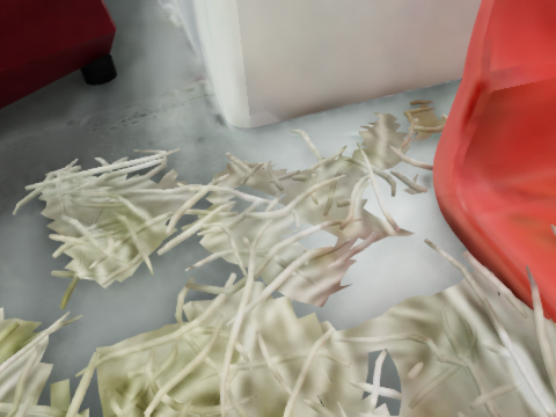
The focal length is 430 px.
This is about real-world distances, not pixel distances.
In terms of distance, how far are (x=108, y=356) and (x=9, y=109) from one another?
253 mm

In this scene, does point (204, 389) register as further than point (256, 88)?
No

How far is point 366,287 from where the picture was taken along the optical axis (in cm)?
19.5

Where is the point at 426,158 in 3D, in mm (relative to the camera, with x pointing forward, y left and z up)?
(256, -85, 29)

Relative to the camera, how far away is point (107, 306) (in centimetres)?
19.3

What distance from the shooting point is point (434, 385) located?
0.160 meters

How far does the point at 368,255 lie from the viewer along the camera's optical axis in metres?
0.208

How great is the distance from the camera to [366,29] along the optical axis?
25.7 centimetres

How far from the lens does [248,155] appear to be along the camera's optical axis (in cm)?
26.6

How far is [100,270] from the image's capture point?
0.202m

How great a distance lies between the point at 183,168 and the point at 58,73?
0.476 feet

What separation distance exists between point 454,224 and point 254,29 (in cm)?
14.5

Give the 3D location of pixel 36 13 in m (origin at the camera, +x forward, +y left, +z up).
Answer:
(0.275, 0.161, 0.130)

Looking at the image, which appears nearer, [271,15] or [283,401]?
[283,401]

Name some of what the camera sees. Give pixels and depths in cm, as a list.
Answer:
- shredded vegetable (426,130): 26.4 cm

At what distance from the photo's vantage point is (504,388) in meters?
0.155

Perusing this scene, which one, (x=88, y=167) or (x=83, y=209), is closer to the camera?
(x=83, y=209)

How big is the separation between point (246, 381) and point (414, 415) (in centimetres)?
6.0
